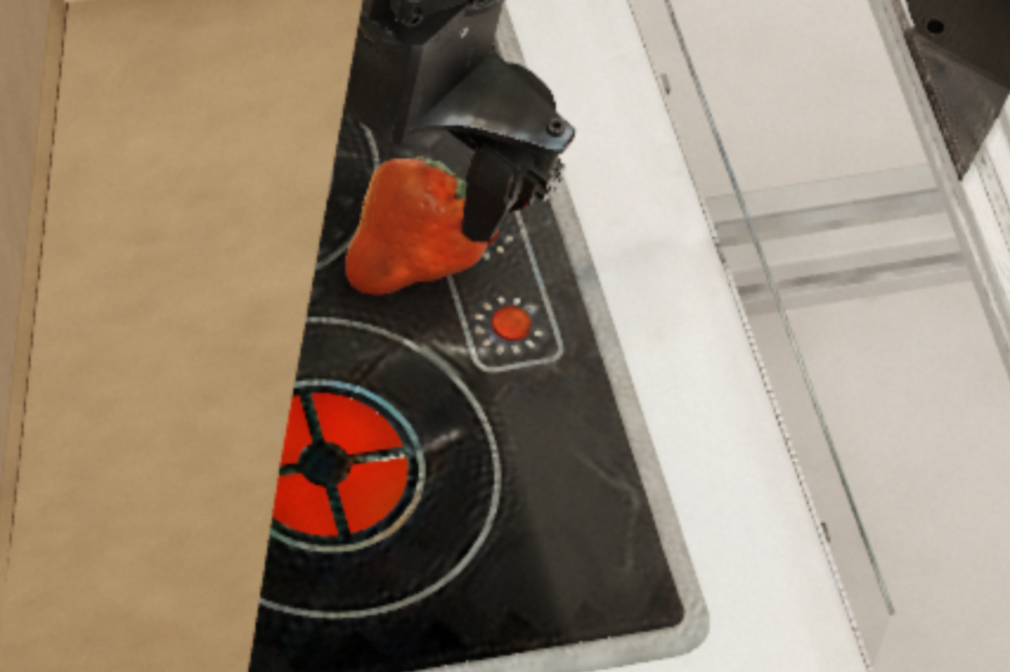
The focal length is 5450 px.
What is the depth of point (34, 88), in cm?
130.4
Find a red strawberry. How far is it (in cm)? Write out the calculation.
Location: (400, 244)
Opposite edges: (384, 163), (423, 281)
Apparent span = sqrt((423 - 384)^2 + (281 - 163)^2) = 124 px
Actual span: about 3.9 cm
Depth = focal length * actual span / apparent span = 5450 * 3.9 / 124 = 171.4 cm
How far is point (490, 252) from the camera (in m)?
1.718
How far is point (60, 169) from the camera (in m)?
1.322
